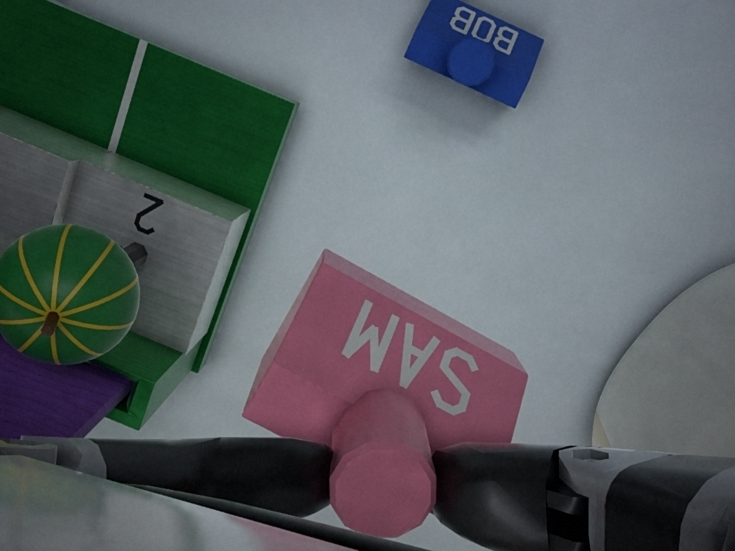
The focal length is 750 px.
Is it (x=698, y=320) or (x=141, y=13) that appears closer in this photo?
(x=698, y=320)

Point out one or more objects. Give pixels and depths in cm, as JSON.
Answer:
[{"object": "pink name block", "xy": [325, 376], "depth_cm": 11.2}, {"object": "blue name block", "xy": [479, 64], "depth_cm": 22.4}]

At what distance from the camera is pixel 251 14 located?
0.880 feet

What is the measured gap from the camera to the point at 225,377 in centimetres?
30.7

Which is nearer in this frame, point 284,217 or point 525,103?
point 525,103

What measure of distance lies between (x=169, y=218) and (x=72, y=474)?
227 millimetres

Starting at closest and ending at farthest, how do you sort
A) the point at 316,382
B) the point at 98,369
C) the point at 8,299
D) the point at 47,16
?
the point at 316,382, the point at 8,299, the point at 98,369, the point at 47,16

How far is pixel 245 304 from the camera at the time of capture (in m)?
0.30

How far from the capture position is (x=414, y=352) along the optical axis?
0.12 meters

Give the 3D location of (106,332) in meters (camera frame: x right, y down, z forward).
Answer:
(-0.071, 0.016, 0.203)

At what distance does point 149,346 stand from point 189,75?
0.319ft

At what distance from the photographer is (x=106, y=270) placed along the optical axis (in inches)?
7.90

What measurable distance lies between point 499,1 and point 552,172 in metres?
0.06

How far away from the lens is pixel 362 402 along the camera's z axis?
0.361ft

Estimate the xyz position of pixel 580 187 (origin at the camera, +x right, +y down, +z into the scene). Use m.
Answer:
(0.078, -0.032, 0.272)

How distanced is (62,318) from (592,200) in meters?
0.18

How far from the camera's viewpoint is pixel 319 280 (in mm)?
119

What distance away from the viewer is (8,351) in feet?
0.76
